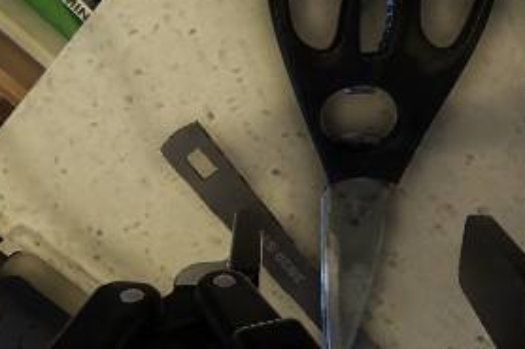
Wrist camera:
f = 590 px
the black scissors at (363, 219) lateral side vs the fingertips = right
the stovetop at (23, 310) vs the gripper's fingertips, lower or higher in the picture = lower
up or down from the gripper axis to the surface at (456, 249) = down
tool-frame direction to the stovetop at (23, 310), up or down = down
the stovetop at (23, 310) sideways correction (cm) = 11.9 to the left
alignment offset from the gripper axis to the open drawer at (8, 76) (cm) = 16.2 to the left and 2.4 up
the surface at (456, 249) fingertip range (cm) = 10.7
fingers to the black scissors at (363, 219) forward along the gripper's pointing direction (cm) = 7.1
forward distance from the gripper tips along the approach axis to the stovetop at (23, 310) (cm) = 3.9
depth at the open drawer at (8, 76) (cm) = 31.2
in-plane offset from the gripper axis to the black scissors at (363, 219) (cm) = 1.4 to the right and 2.3 down
